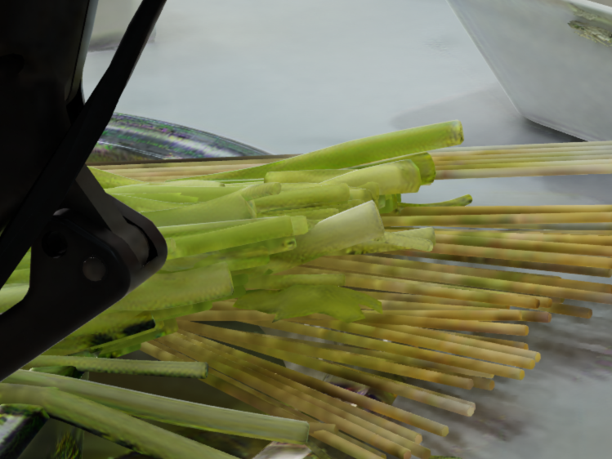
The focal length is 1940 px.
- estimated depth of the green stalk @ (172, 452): 19.9 inches.
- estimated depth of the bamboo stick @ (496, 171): 26.1 inches.
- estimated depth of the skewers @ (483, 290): 23.6 inches.
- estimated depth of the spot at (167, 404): 20.6 inches.
